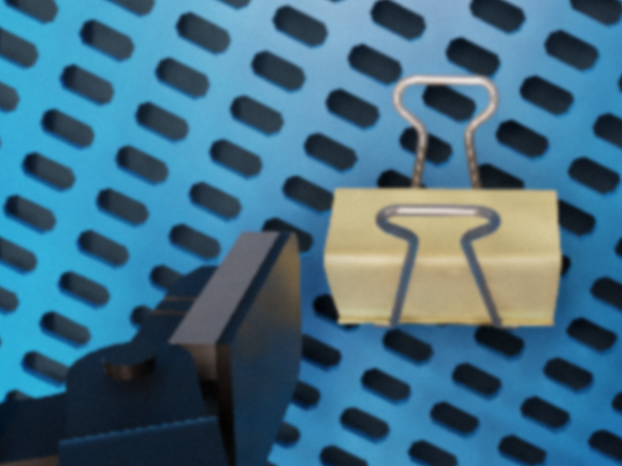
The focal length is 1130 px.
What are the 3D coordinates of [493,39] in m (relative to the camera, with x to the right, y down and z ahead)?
(0.026, -0.027, 0.155)

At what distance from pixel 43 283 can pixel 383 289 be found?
5.4cm

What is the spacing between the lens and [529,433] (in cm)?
17.6

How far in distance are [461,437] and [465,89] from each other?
55 mm

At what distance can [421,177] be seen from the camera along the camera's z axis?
16.3cm

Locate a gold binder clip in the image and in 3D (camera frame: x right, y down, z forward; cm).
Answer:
[387, 271], at (1.0, 0.5, 15.4)

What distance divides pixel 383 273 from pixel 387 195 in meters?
0.013

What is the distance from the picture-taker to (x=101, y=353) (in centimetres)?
11.8

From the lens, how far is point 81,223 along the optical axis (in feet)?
0.574

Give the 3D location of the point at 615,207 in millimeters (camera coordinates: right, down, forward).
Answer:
(44, -4, 161)

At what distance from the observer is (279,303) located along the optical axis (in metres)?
0.145

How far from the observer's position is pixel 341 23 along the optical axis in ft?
0.519

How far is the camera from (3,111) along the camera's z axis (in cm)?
17.1

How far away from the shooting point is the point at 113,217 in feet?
0.571
